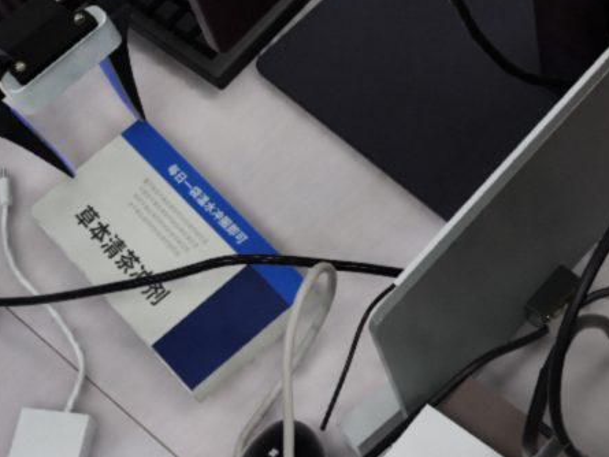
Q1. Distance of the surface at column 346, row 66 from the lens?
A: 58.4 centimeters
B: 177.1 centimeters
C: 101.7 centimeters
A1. C

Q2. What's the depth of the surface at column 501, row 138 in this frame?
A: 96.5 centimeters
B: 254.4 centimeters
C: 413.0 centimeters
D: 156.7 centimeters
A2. A

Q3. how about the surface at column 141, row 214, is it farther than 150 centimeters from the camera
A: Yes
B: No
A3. B

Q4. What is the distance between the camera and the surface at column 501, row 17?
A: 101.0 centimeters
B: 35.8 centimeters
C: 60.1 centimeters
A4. A

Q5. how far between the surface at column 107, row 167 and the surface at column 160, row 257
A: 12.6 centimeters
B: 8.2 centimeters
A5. B

